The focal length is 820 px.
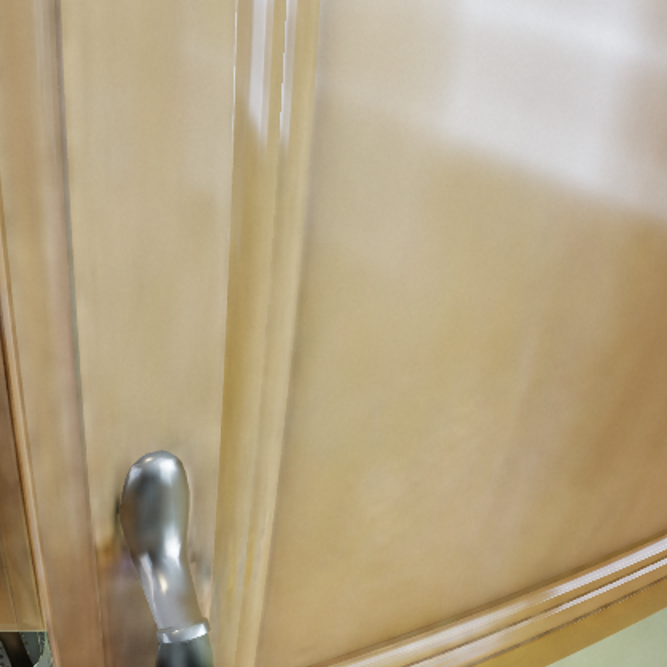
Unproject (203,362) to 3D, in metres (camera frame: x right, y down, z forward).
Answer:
(-0.024, 0.005, 0.151)

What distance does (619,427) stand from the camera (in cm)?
26.1

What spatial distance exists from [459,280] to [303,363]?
4.2 centimetres

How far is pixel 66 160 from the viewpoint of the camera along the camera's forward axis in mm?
119

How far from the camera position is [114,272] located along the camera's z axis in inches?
5.21

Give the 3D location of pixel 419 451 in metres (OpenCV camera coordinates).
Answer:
(0.023, 0.031, 0.215)

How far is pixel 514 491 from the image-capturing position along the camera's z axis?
24.8 centimetres

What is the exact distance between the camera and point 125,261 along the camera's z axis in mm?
132

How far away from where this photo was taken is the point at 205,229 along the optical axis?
137 mm

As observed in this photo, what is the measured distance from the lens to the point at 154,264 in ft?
0.445

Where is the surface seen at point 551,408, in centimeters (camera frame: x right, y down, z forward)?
(6.4, 2.1, 23.5)

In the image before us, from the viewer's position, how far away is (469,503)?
0.239 metres

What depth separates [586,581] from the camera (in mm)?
300
